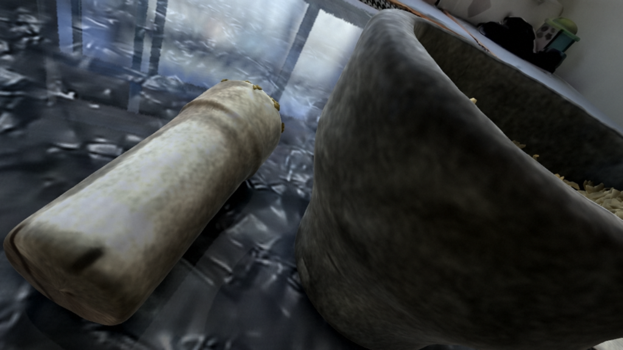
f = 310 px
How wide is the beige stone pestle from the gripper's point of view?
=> 3.3 cm
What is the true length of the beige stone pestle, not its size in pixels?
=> 9.5 cm
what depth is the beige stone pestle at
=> 9.1 cm
